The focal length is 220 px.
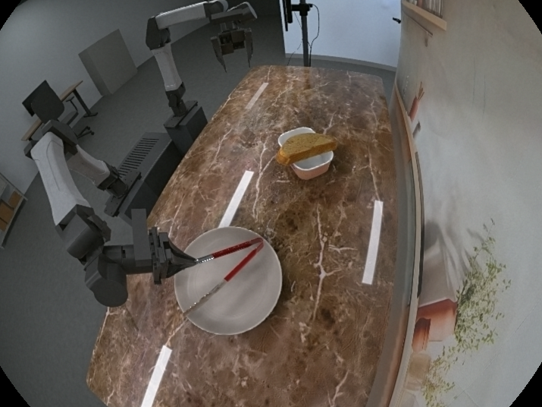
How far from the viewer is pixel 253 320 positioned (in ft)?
1.355

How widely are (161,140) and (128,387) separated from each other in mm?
1029

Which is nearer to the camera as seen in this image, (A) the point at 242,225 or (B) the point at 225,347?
(B) the point at 225,347

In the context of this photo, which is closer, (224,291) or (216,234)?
(224,291)

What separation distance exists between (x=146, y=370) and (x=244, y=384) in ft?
0.826

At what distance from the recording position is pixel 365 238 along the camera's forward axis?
1.630 feet

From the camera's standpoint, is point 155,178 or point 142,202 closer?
point 142,202

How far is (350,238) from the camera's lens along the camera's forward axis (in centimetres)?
50.2

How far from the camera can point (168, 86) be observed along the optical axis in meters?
0.724

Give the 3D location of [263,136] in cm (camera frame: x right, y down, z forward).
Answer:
(-2.6, -23.0, 72.7)

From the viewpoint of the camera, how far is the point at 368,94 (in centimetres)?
81.5

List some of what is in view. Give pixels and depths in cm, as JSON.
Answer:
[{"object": "bread slice", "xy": [301, 143], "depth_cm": 57.0}]

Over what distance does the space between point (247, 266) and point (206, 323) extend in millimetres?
162

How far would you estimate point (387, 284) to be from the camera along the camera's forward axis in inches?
16.91

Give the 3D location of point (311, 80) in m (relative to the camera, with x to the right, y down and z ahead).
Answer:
(0.191, -0.577, 0.910)

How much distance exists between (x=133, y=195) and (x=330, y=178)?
661 mm

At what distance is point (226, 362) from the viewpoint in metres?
0.382

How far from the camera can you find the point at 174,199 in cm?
63.0
